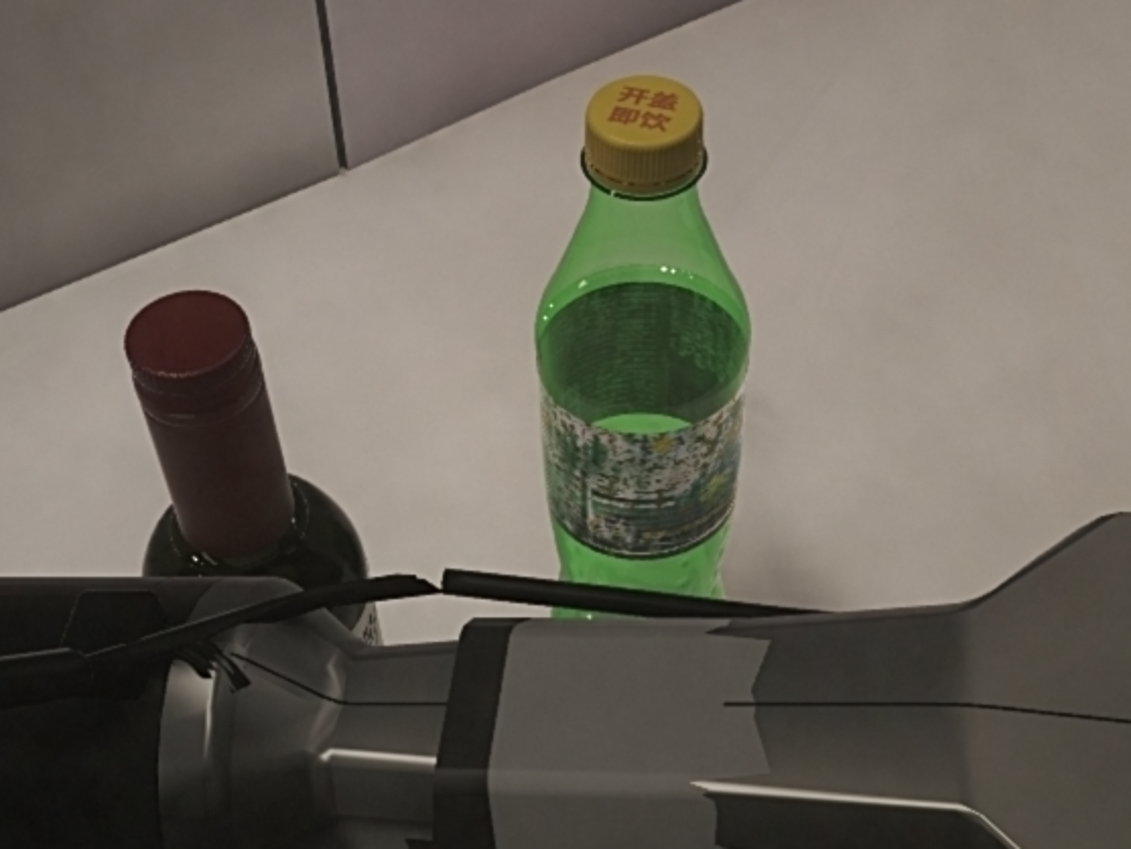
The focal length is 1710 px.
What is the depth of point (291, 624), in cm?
26.3
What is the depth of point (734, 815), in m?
0.240
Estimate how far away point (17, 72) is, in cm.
66.9
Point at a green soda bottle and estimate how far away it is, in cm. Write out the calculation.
Location: (648, 334)
Edge pixels: (536, 360), (746, 376)
Apparent size = √((746 - 536)² + (376 - 360)²) = 211 px
Actual size ≈ 6.0 cm
Distance from the camera = focal length × actual size / apparent size = 1710 × 6.0 / 211 = 48.6 cm
